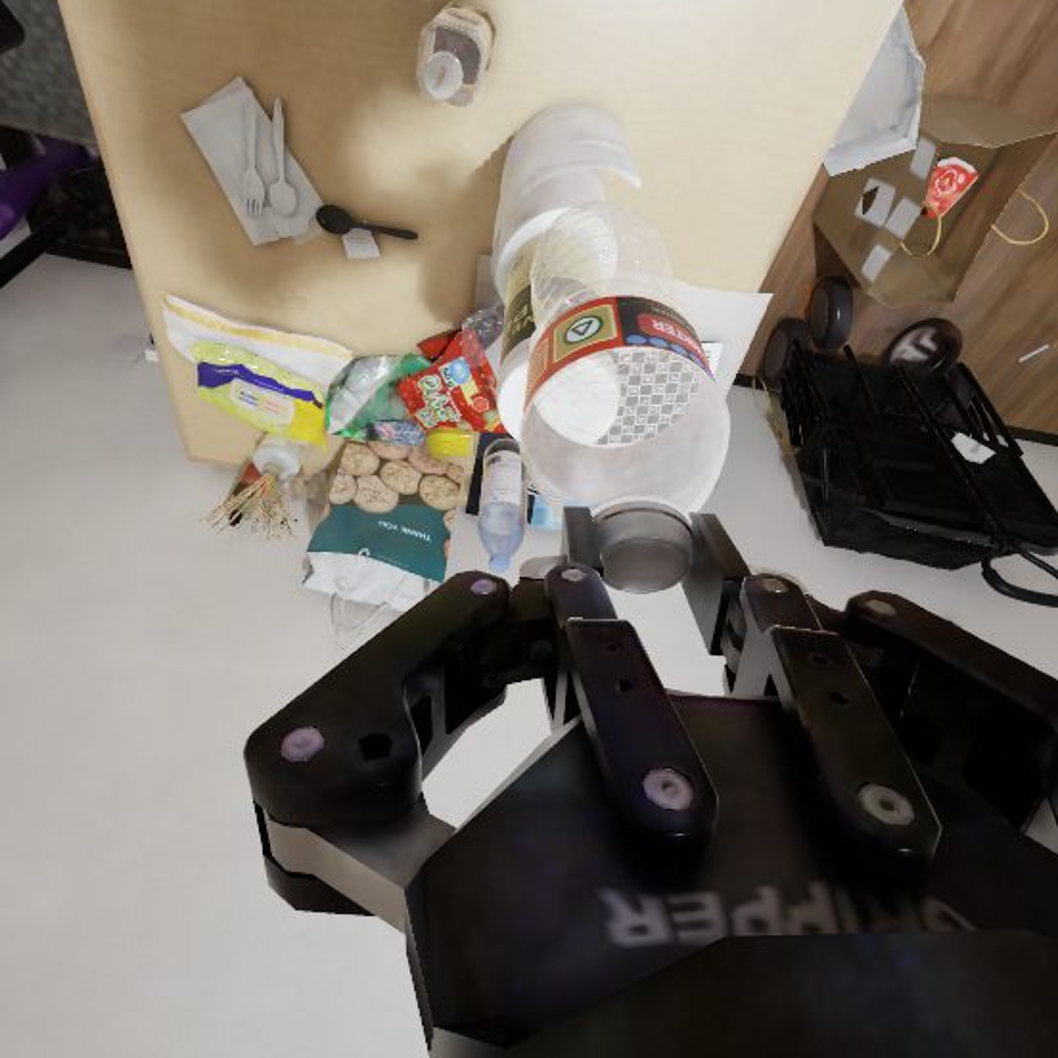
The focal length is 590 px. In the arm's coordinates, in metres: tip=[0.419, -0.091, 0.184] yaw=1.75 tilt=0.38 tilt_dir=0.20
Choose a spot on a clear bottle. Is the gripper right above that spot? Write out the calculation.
Clear bottle: pixel (589, 401)
Going straight down, the gripper lands at: (598, 266)
Error right in the image ≈ -0.014 m
Error up in the image ≈ 0.027 m (measured in the arm's xy plane; from this camera angle, the point appears below the landing spot)
Image right, in the arm's axes = (cos(yaw), sin(yaw)) = (cos(1.75), sin(1.75)) = (-0.178, 0.984)
Image up, in the arm's axes = (-sin(yaw), cos(yaw)) = (-0.984, -0.178)
Move = error right × image right + error up × image up = -0.014 × (-0.178, 0.984) + 0.027 × (-0.984, -0.178) = (-0.024, -0.019) m
Target = tip + move = (0.419, -0.091) + (-0.024, -0.019) = (0.395, -0.110) m
Length of the move = √((-0.024)² + (-0.019)²) = 0.031 m
Lined up (within 0.02 m)? 0.031 ≥ 0.02, so no
